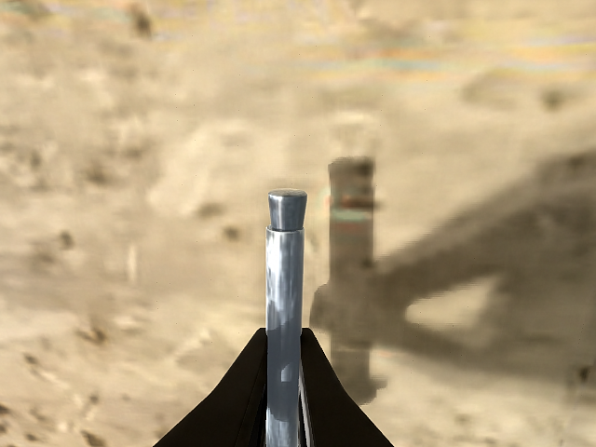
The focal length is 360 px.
Do you think the point at x=296, y=391 or the point at x=219, y=395 is closer to the camera? -> point at x=219, y=395
Depth of the metal bolt seen at x=279, y=199 from the viewer, in millimetres? -> 84
If I'm looking through this camera, how far away is the point at x=307, y=368, in millimetres? -> 78
What's the depth to the point at x=299, y=313, in millimetres? -> 94
Q: distance between the point at x=299, y=313 and the metal bolt seen at x=279, y=199, in millimetres? -> 31
Would you say the point at x=242, y=364 lies more than 34 millimeters from where the camera is? Reply YES or NO. -> YES.
How far are the point at x=242, y=364 and the point at x=219, y=395 from each other, in millimetres? -> 12
How far off is the point at x=308, y=402 from whoever took this picture, in millimetres? -> 66
